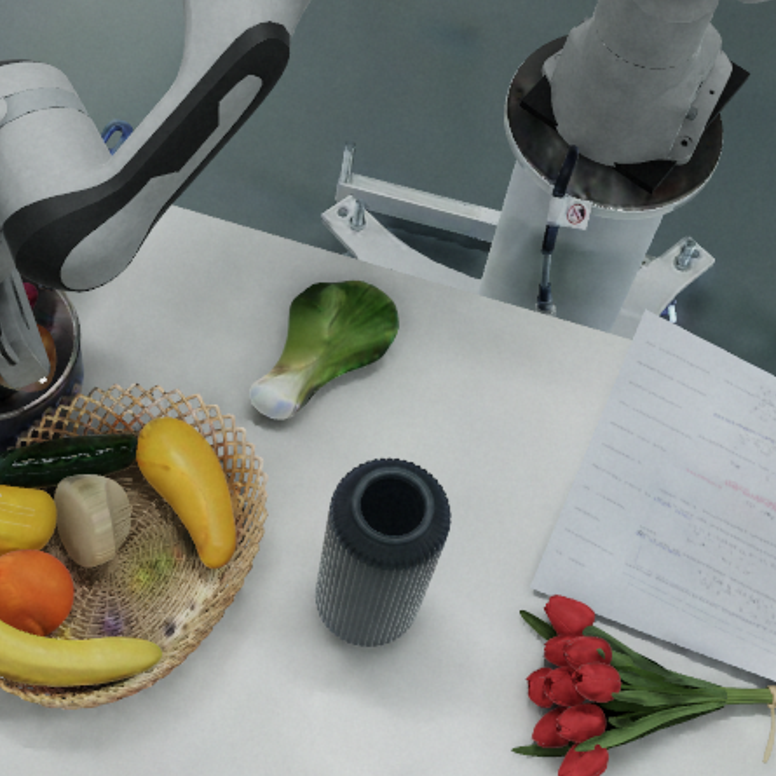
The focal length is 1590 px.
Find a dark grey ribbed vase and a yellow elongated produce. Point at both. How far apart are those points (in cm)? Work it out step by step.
Dark grey ribbed vase: pixel (365, 539), depth ≈ 122.3 cm
Yellow elongated produce: pixel (173, 459), depth ≈ 138.6 cm
Difference across the image ≈ 18.6 cm
Depth difference = 138.6 - 122.3 = 16.3 cm
Total distance = √(difference across the image² + depth difference²) = √(18.6² + 16.3²) = 24.7 cm
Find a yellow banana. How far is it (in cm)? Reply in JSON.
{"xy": [100, 656], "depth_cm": 130.6}
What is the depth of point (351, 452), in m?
1.478
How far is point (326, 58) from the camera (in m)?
2.617
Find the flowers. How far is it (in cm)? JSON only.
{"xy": [680, 698], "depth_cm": 137.4}
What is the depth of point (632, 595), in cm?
144.5
